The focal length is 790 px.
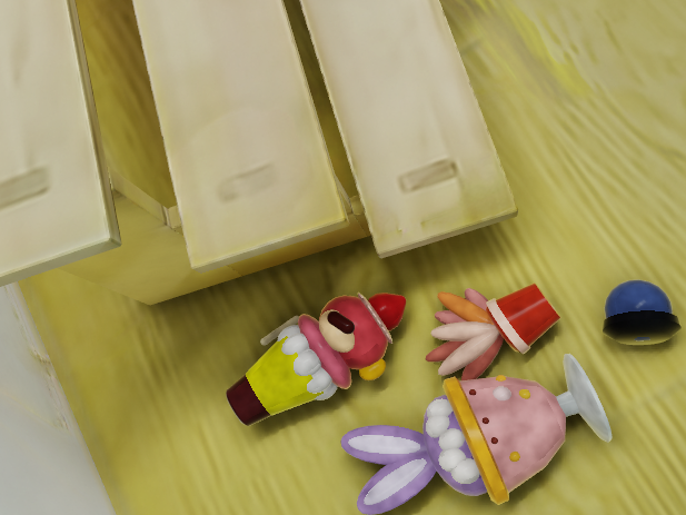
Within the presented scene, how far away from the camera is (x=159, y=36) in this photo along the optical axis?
0.319 meters

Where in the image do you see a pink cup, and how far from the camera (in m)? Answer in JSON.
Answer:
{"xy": [477, 456], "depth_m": 0.323}

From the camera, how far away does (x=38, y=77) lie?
25.6cm

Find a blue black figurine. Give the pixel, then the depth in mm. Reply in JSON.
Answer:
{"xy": [628, 300], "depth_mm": 344}

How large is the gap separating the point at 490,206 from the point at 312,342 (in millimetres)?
96

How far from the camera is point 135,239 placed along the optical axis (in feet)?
1.018

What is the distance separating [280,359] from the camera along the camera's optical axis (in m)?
0.355

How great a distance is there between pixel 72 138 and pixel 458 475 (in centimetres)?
19.9

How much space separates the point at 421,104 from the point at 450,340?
0.353 ft

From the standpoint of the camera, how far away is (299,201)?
0.957 feet

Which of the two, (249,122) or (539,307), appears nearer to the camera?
(249,122)

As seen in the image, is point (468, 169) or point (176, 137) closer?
point (176, 137)

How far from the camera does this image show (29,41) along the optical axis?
26.0cm

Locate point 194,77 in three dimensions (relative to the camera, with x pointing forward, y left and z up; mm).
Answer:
(312, 60, 73)

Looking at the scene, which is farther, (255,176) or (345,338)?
(345,338)

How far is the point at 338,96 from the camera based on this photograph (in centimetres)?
36.2

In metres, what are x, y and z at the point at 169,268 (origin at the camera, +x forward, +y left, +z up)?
(0.358, 0.080, -0.005)

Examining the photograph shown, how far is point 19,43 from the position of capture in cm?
26.1

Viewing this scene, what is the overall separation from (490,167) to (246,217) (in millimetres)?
112
